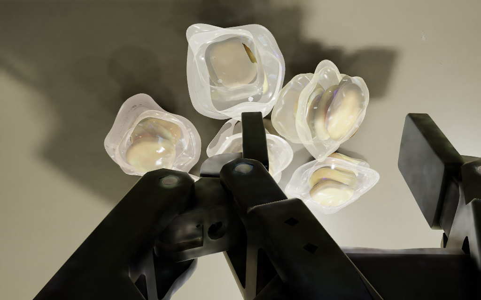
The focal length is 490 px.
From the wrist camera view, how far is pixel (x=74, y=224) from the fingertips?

22.0 centimeters

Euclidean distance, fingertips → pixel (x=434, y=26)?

10.7 centimeters

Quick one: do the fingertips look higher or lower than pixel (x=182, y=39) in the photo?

lower

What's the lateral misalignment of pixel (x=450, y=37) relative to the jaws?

7.4 centimeters right

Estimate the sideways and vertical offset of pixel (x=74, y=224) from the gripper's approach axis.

14.4 centimeters left, 12.2 centimeters down

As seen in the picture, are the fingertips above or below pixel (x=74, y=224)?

above

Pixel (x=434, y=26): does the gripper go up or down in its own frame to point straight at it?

up

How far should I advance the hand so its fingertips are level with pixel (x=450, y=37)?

8.6 centimeters

